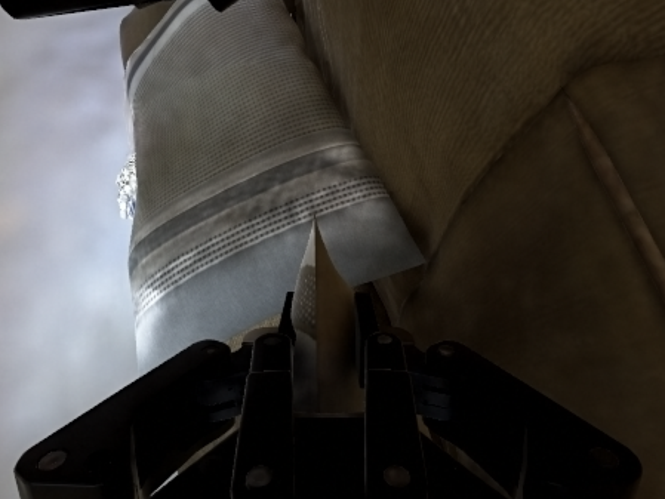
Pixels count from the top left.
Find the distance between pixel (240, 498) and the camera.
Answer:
7.8 cm
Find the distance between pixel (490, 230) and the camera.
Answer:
26.2 cm
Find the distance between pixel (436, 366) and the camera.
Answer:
12.8 cm
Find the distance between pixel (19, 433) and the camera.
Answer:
100.6 cm
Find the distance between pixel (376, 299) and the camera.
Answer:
72.3 cm
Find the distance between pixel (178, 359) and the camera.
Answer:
12.7 cm
